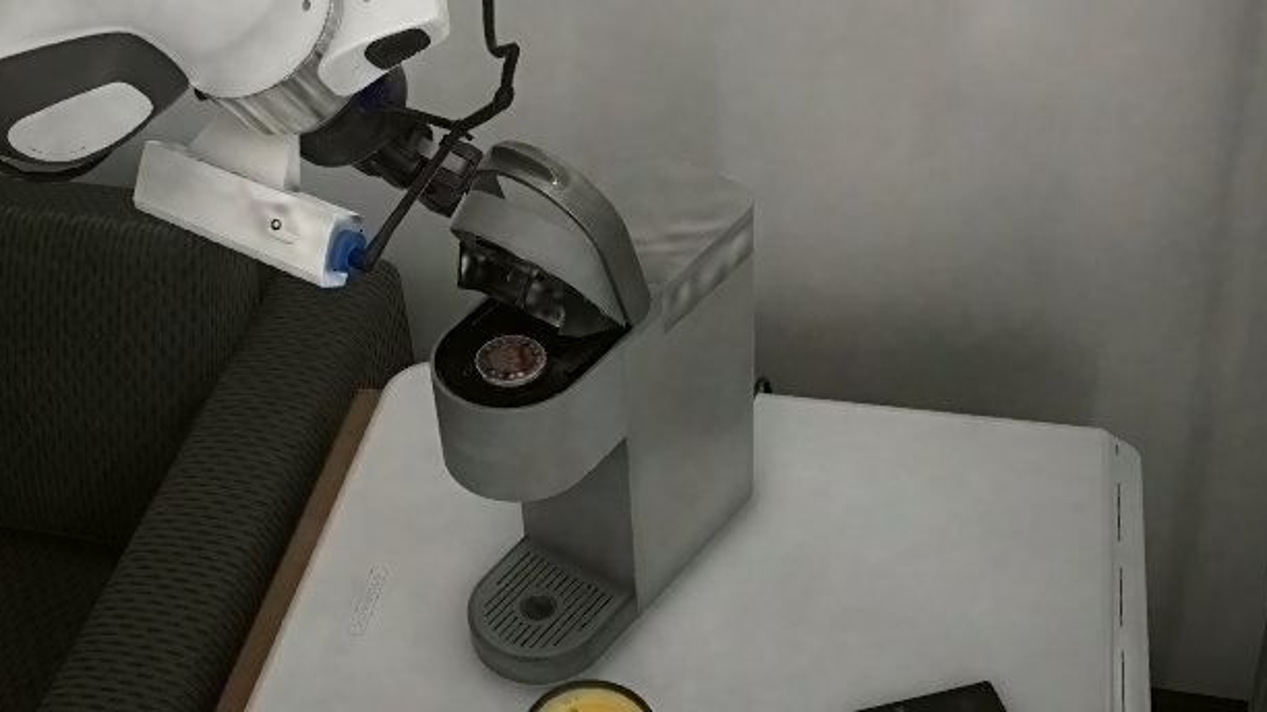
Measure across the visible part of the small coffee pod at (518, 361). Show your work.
Physical size ≈ 4.5 cm
Edge pixels: (476, 361), (543, 361)
Size in pixels = 543 - 476 = 67 px
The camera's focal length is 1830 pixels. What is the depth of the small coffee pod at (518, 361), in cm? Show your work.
Distance = focal length * physical size / size in pixels = 1830 * 4.5 / 67 = 122.9 cm
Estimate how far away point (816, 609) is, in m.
1.377
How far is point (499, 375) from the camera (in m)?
1.196
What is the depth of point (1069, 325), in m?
1.721
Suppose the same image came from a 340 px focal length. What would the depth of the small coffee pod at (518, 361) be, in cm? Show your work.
Distance = focal length * physical size / size in pixels = 340 * 4.5 / 67 = 22.8 cm
